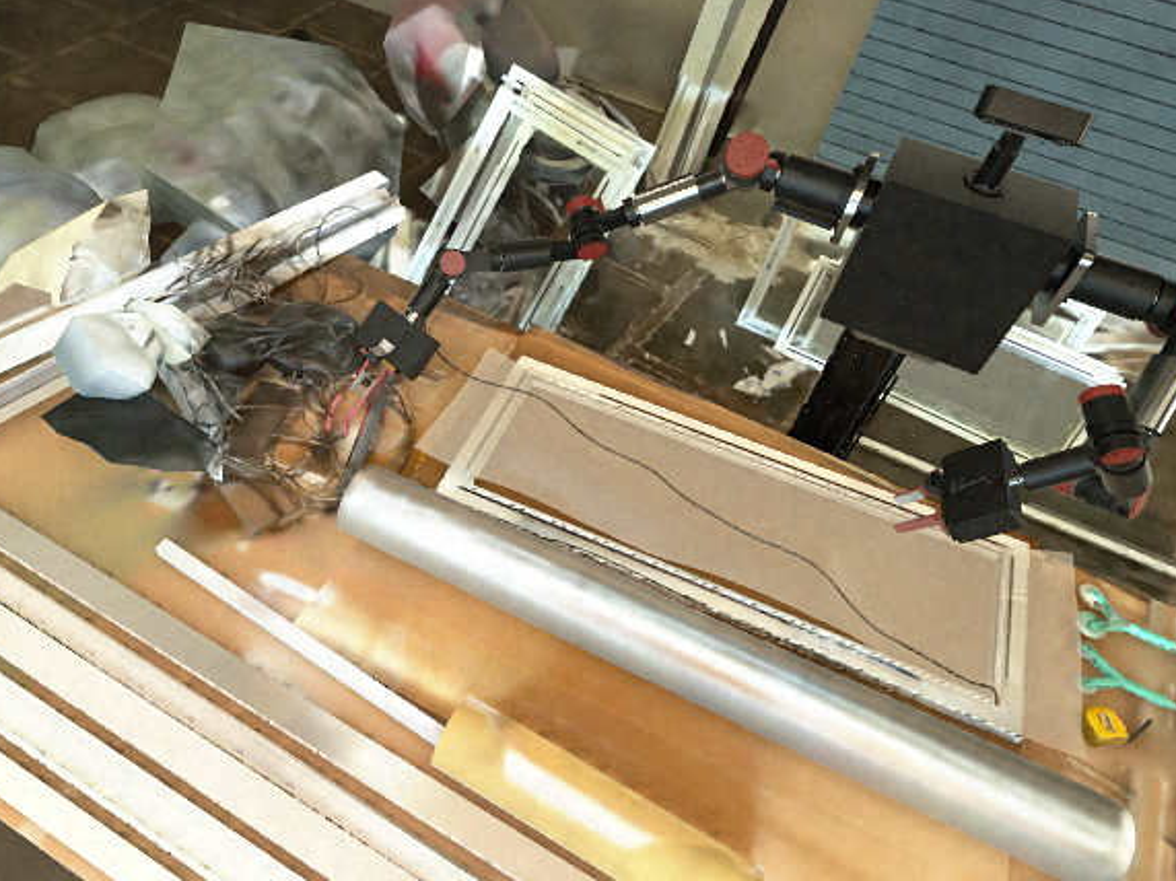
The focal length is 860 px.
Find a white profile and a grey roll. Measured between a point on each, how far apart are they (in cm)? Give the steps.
White profile: pixel (25, 729), depth ≈ 120.1 cm
Grey roll: pixel (940, 766), depth ≈ 118.8 cm
Difference across the image ≈ 127.0 cm
Depth difference = 120.1 - 118.8 = 1.3 cm
Straight-line distance = √(difference across the image² + depth difference²) = √(127.0² + 1.3²) = 127.0 cm
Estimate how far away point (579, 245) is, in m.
1.662
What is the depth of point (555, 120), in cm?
255.5
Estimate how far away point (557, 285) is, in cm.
257.5
